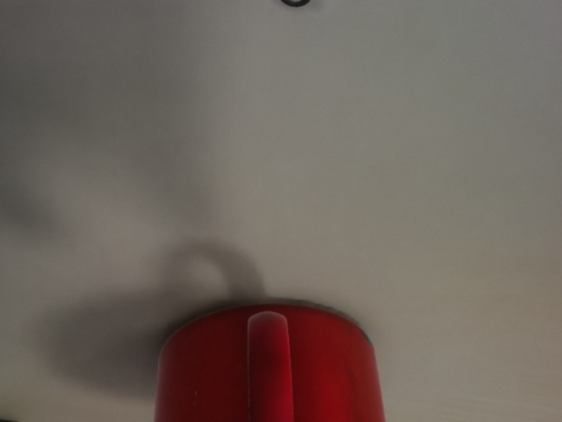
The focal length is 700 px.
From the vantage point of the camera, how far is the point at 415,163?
177 millimetres

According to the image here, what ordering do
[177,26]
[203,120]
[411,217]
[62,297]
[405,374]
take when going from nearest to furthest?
[177,26], [203,120], [411,217], [62,297], [405,374]

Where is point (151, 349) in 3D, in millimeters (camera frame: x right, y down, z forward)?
(-47, 50, 251)

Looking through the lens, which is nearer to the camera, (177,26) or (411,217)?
(177,26)

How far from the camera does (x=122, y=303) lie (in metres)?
0.23

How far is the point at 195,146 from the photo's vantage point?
168 mm

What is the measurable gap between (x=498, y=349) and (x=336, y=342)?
0.08m

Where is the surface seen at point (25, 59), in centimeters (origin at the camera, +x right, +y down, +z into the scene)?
(-5.3, -3.2, 14.5)

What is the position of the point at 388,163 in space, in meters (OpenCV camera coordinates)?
(0.027, -0.012, 0.176)

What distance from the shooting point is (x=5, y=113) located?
6.17 inches

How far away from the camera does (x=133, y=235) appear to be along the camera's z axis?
0.641 ft

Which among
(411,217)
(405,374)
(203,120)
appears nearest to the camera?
(203,120)

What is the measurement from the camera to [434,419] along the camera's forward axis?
0.32 m

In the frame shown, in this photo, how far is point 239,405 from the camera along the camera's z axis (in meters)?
0.20

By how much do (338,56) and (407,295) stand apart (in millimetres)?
105

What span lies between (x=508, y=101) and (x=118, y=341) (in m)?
0.16

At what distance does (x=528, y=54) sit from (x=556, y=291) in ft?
0.35

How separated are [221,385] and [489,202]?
0.09 metres

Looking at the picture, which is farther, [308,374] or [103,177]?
[308,374]

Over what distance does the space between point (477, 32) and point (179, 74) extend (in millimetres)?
63

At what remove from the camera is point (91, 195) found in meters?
0.18

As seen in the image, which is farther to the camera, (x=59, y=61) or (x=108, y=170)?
(x=108, y=170)

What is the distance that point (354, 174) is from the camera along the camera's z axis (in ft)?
0.59
